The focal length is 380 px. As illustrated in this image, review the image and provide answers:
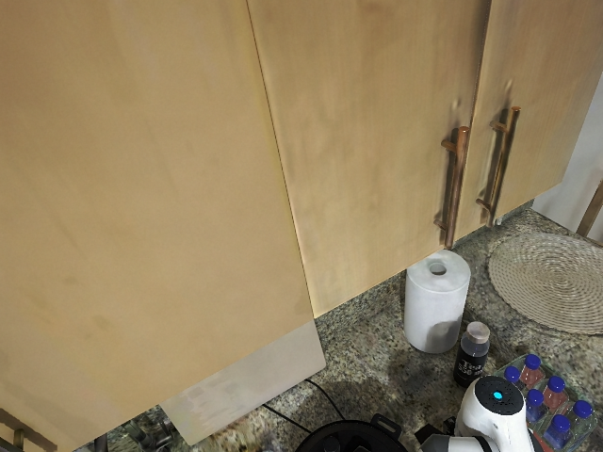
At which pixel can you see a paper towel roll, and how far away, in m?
(441, 278), 0.983 m

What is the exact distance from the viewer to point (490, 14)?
0.429 meters

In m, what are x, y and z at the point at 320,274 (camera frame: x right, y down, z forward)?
(0.027, 0.067, 0.530)

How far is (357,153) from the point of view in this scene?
1.458 feet

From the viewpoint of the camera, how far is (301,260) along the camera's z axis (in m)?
0.496

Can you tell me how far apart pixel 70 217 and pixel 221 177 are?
0.135 metres

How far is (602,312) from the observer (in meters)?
1.022

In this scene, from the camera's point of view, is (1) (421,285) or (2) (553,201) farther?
(2) (553,201)

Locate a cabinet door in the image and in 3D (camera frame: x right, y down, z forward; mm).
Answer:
(353,70), at (52, -156, 384)

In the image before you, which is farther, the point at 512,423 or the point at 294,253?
the point at 512,423

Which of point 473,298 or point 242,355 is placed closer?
point 242,355

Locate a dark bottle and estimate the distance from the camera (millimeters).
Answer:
(471, 344), 928 millimeters

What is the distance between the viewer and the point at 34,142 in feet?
0.946

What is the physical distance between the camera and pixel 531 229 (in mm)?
1288

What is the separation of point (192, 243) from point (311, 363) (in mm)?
812

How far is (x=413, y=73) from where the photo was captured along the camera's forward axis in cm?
42.2

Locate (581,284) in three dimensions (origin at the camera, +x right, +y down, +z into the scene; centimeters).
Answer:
(79.6, 16.7, 109.3)

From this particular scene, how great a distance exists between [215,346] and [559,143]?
63.5 cm

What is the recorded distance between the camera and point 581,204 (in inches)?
63.97

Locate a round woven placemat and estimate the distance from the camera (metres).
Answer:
[551, 294], 1.085 metres

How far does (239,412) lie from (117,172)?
92.0 cm
